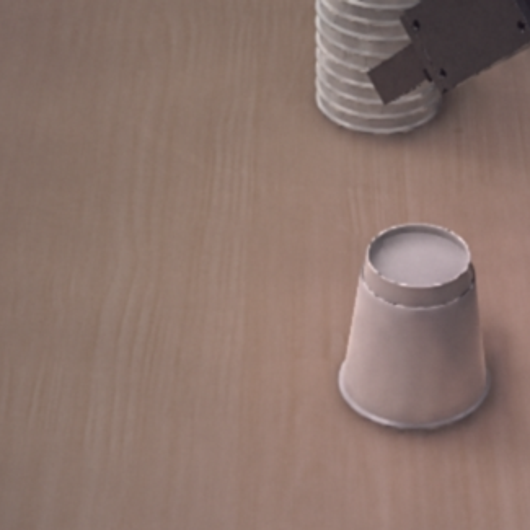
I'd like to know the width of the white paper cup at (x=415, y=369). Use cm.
The width across the white paper cup at (x=415, y=369) works out to 7.5 cm.
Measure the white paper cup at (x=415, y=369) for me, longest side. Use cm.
Measured end to end, the white paper cup at (x=415, y=369) is approximately 11.6 cm.
